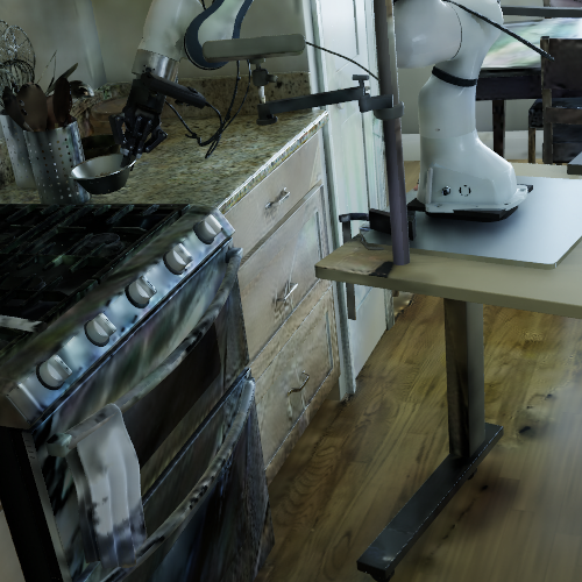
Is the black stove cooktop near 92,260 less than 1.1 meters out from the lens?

Nope.

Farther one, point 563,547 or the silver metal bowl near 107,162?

point 563,547

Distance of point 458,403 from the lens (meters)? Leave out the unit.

2.49

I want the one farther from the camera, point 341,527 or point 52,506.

point 341,527

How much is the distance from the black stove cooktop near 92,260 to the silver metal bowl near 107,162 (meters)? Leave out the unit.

0.31

